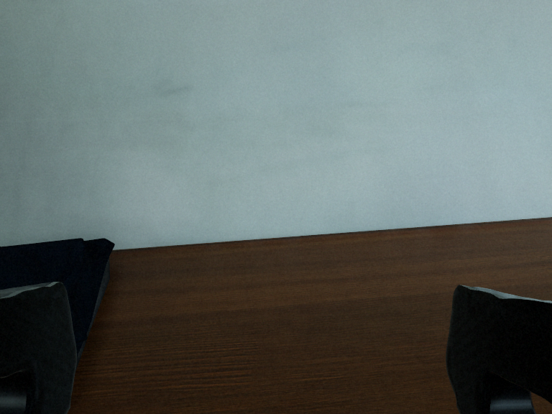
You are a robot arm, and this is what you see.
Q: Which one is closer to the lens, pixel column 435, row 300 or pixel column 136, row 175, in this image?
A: Pixel column 435, row 300, by the look of it.
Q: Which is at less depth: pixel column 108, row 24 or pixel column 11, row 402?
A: pixel column 11, row 402
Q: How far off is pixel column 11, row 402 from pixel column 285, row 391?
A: Roughly 33 cm.
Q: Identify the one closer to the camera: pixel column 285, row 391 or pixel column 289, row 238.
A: Pixel column 285, row 391 is closest.
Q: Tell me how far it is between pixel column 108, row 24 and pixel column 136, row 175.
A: ~15 cm
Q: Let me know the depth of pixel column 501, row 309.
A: Maybe 7 cm.
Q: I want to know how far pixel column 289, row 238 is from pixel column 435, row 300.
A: I get 19 cm.
